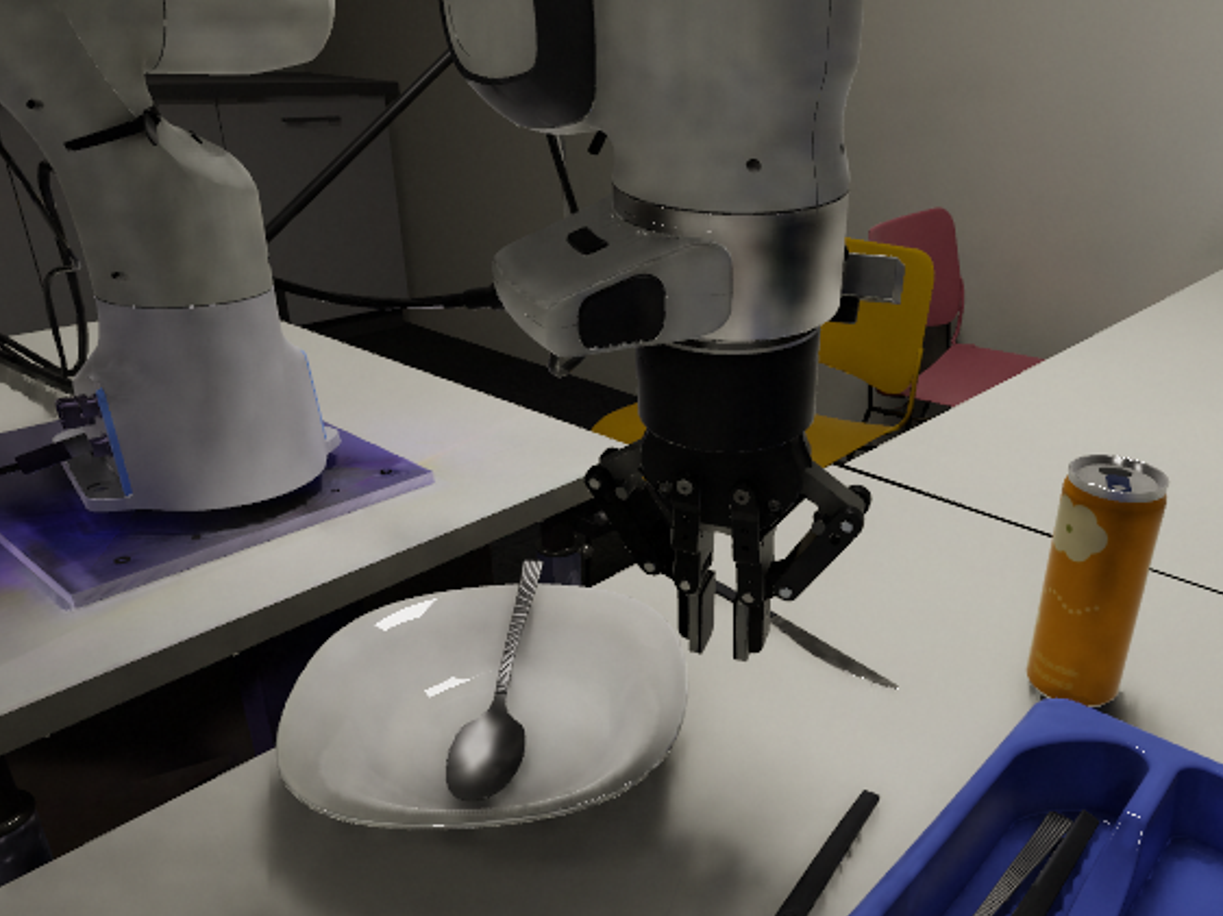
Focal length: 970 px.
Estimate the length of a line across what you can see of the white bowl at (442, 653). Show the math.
Physical size ≈ 21.0 cm
Edges: (282, 715), (687, 698)
Size in the image = sqrt((687 - 282)^2 + (715 - 698)^2) = 405 px
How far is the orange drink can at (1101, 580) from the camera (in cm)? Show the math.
Physical size ≈ 5.6 cm
Edges: (1047, 568), (1144, 590)
Size in the image = sqrt((1144 - 1047)^2 + (590 - 568)^2) = 99 px
Depth = focal length * physical size / size in the image = 970 * 5.6 / 99 = 54.9 cm
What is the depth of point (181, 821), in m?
0.486
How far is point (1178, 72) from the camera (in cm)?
196.9
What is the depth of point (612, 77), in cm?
32.9
